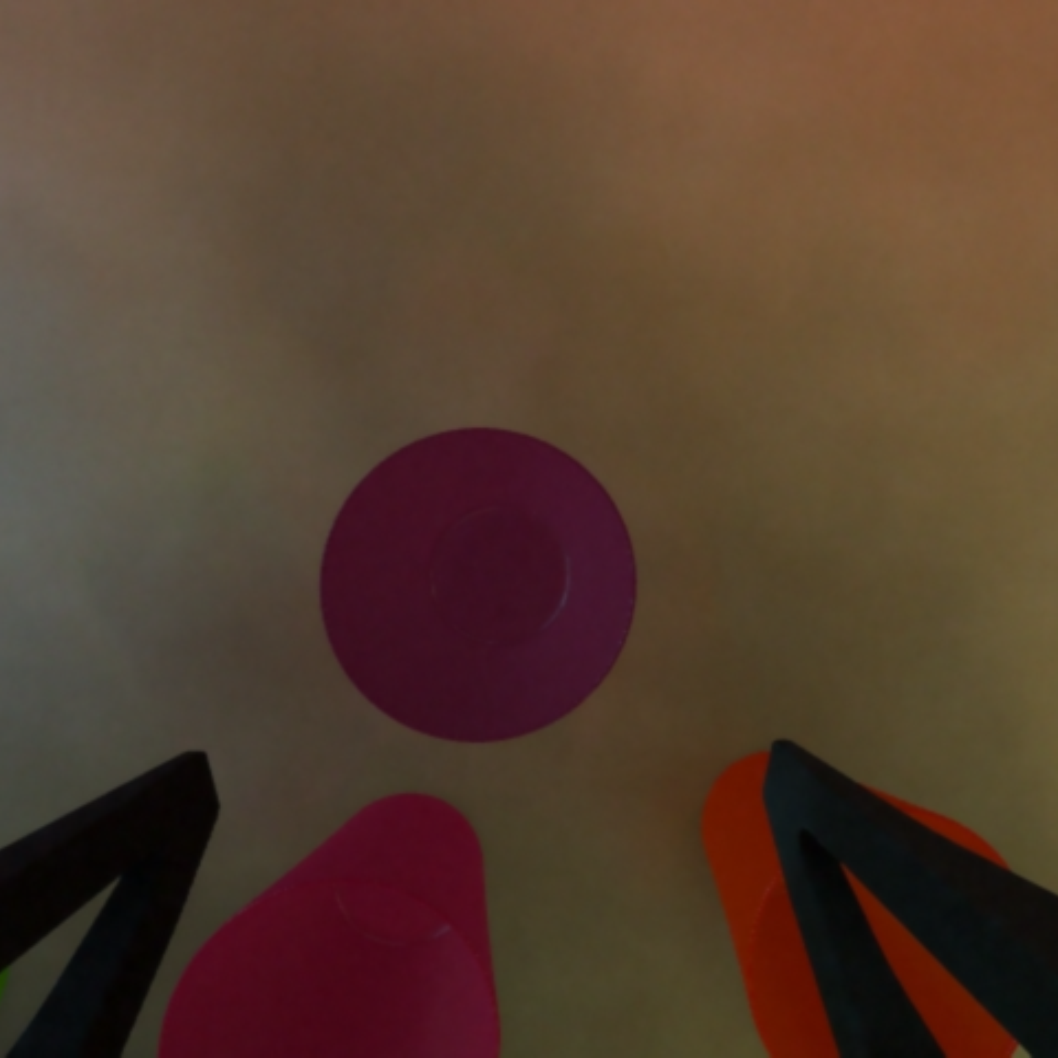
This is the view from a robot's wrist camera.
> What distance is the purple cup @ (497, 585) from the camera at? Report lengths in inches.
About 8.9 in from the camera.
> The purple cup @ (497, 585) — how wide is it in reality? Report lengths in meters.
roughly 0.082 m
